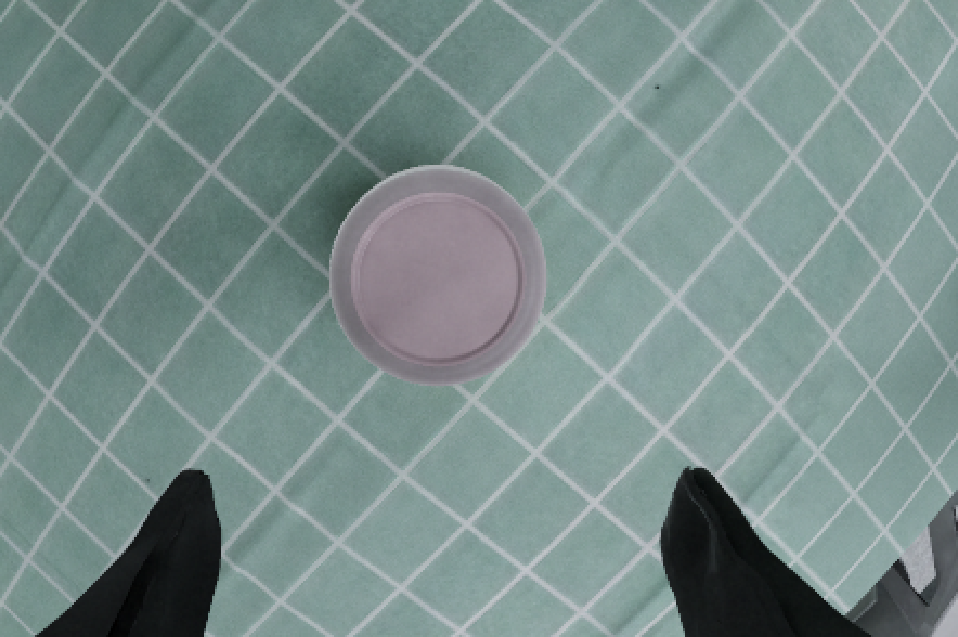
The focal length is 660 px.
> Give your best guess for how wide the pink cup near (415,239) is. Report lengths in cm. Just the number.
5.5
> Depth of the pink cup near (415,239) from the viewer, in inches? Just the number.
6.5
